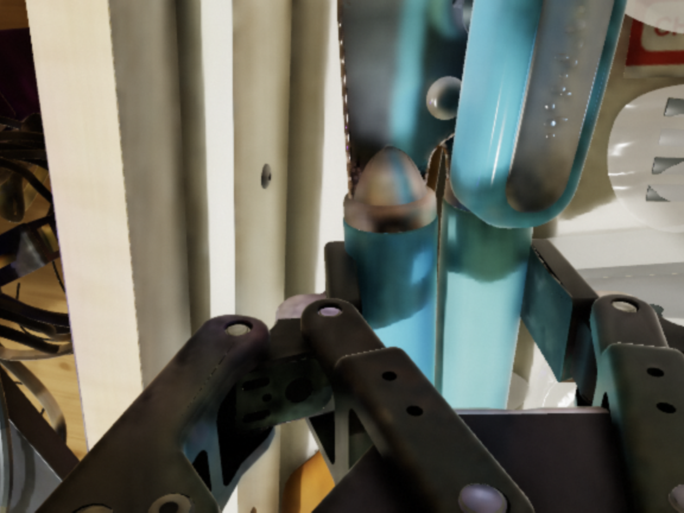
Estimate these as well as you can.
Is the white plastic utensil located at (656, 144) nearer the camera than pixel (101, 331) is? No.
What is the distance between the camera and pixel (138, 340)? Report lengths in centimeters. 15.0
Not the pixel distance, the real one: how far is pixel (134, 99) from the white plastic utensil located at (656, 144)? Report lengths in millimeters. 148
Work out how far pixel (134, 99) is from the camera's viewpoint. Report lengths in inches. 5.2
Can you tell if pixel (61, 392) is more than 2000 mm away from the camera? No.
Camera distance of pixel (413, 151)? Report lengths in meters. 0.149
